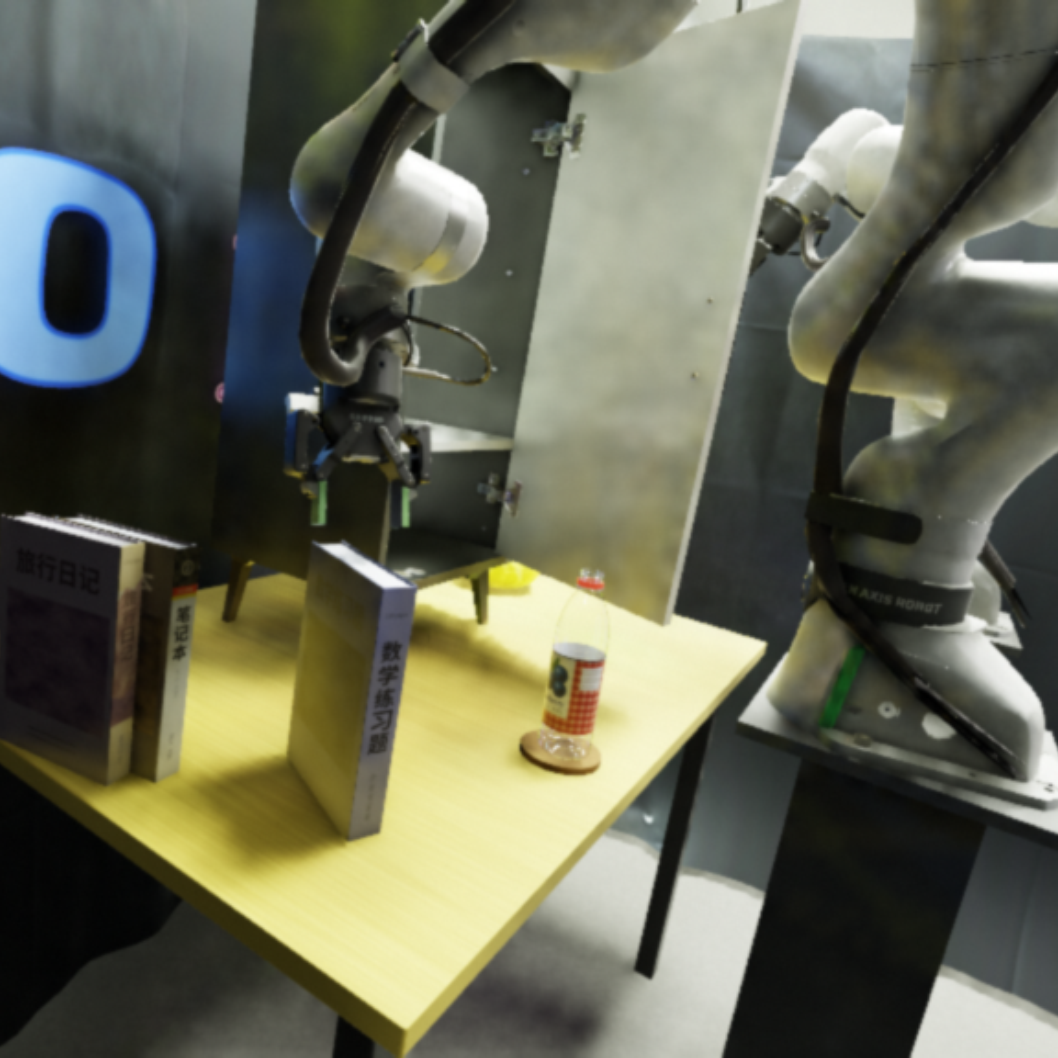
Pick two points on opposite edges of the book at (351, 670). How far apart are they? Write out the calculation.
True size ≈ 25.7 cm
Edge pixels: (333, 822), (365, 554)
Size in pixels = √((365 - 333)² + (822 - 554)²) = 270 px
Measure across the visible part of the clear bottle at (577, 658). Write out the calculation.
True size ≈ 22.4 cm
Edge pixels: (561, 758), (593, 569)
Size in pixels = √((593 - 561)² + (758 - 569)²) = 192 px
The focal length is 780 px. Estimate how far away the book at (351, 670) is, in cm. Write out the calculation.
Distance from the camera = focal length × true size / size in pixels = 780 × 25.7 / 270 = 74.2 cm
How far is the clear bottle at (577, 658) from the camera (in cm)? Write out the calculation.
Distance from the camera = focal length × true size / size in pixels = 780 × 22.4 / 192 = 91.0 cm
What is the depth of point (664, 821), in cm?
210.6
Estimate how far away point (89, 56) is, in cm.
103.3
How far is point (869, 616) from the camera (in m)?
0.621
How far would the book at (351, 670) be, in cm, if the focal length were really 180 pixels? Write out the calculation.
Distance from the camera = focal length × true size / size in pixels = 180 × 25.7 / 270 = 17.1 cm
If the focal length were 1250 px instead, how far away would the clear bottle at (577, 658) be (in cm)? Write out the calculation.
Distance from the camera = focal length × true size / size in pixels = 1250 × 22.4 / 192 = 145.8 cm
